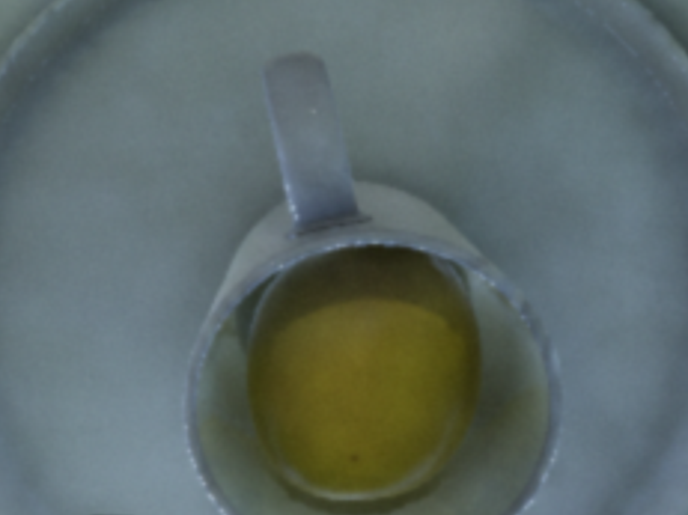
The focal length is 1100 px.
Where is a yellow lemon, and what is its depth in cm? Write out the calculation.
Pixel: (323, 379)
Opposite edges: (247, 372), (481, 372)
Apparent span = 481 - 247 = 234 px
Actual span ≈ 6.1 cm
Depth = focal length · actual span / apparent span = 1100 · 6.1 / 234 = 28.7 cm
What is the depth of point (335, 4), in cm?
33.2
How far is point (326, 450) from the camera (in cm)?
28.0
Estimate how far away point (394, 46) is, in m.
0.335
